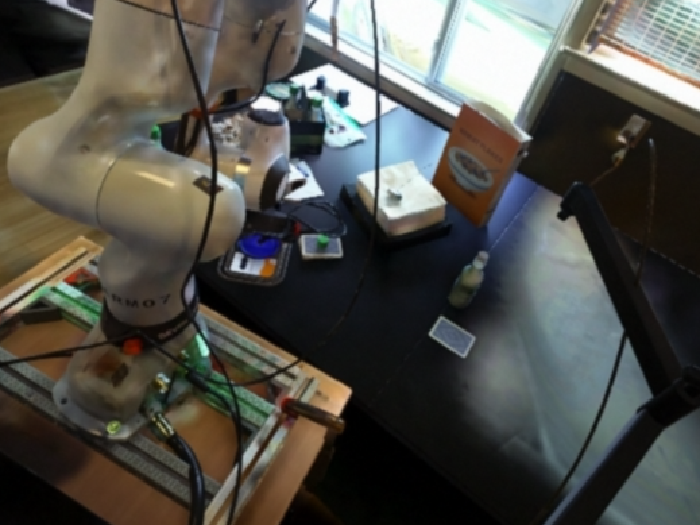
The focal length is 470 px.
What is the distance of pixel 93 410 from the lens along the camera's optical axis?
691mm

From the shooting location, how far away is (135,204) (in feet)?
1.61

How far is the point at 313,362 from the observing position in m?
0.91

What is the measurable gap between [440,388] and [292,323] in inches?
12.58

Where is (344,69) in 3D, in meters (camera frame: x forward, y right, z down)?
(2.346, -0.025, -0.996)

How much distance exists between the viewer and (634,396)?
3.226 ft

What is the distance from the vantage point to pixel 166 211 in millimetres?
488

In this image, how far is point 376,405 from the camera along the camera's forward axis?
87.8 cm

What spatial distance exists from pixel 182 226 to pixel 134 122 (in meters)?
0.12

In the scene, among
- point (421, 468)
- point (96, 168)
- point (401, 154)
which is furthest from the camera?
point (401, 154)

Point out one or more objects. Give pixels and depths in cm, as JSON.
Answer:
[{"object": "orange box", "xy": [487, 163], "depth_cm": 113.0}, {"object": "clear lid", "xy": [255, 271], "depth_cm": 102.3}, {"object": "cream cloth", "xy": [391, 177], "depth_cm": 116.9}, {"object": "bottle carrier", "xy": [310, 136], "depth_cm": 127.4}, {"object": "black slab", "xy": [414, 238], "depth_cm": 113.6}]

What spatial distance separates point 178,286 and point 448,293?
0.64m

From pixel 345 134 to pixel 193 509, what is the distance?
105.0 centimetres

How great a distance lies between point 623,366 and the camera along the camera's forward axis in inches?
40.54

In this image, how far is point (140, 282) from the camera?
0.58 m

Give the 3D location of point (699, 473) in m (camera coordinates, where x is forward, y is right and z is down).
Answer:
(0.894, 0.687, 0.413)

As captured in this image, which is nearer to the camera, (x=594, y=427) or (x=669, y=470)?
(x=594, y=427)

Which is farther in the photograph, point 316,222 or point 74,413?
point 316,222
